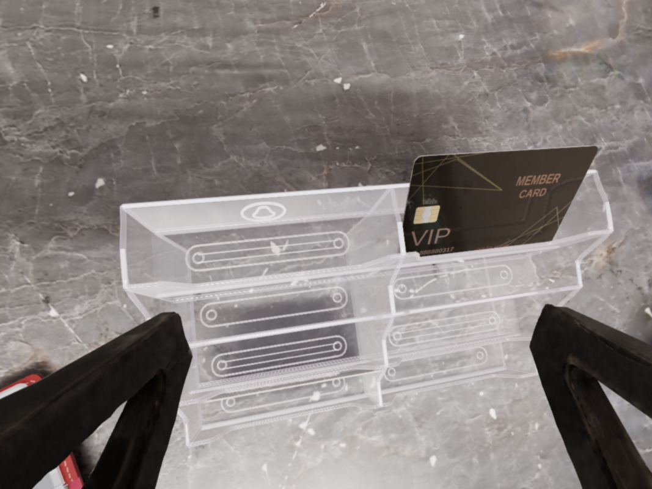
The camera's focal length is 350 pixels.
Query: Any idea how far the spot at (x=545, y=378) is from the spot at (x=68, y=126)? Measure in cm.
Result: Estimated: 27.2 cm.
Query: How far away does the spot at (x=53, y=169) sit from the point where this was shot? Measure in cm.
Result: 21.4 cm.
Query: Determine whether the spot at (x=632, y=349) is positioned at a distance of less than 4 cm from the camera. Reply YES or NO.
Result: NO
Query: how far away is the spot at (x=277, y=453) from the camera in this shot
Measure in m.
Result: Estimated at 0.208 m.
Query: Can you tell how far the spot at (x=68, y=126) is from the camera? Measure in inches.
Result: Around 8.6 in.
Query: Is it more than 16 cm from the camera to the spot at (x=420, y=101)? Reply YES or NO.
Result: YES
